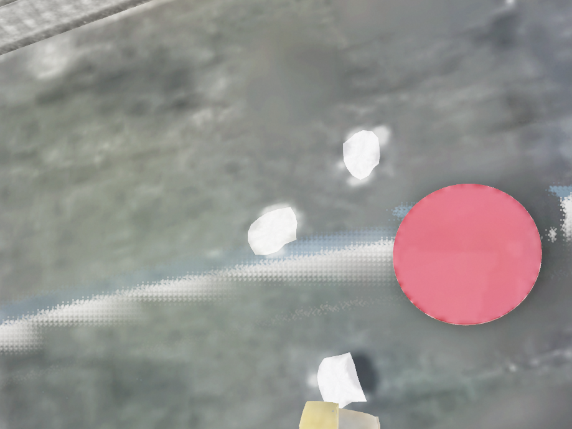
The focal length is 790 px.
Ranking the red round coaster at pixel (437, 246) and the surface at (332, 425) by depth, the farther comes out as the red round coaster at pixel (437, 246).
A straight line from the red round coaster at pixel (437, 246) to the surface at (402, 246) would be 2.2 centimetres long.
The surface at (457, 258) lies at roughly 47.9 centimetres from the camera.
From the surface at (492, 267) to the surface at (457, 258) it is 2.2 centimetres.
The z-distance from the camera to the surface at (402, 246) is 49.4 centimetres.
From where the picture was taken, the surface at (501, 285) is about 46.5 centimetres away.
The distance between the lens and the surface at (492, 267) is 47.1 centimetres.
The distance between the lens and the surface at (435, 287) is 47.8 centimetres.
